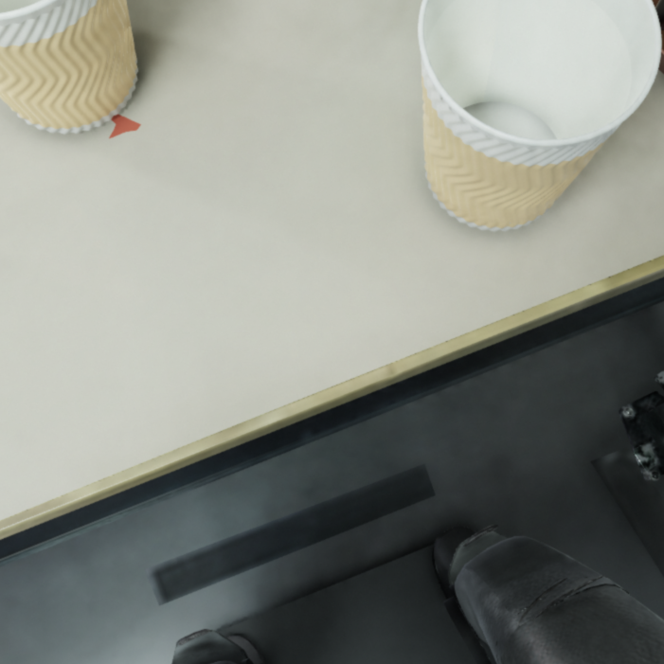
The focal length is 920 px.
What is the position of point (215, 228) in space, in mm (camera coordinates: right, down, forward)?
(-43, -38, 347)

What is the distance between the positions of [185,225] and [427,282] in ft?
0.306

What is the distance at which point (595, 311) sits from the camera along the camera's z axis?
994 mm

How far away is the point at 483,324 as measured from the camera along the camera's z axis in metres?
0.335

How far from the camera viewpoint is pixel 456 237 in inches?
13.59

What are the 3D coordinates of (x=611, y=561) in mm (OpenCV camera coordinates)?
(330, 271, 1060)

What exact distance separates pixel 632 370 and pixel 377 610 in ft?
1.415

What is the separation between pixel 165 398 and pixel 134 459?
0.080 feet

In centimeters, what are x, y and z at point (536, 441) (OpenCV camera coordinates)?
(25.0, 13.4, 110.3)

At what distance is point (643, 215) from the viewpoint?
34.7cm

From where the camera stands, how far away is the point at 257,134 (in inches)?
14.11

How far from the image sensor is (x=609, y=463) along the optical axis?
109.4cm

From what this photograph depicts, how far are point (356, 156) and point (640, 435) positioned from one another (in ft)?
2.596

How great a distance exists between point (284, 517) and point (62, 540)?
10.20 inches

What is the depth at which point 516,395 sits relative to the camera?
1.120 metres

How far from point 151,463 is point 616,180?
0.204 metres

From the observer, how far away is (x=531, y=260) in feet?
1.122

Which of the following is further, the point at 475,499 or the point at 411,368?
the point at 475,499

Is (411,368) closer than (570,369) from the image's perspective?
Yes

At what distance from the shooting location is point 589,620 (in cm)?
47.1
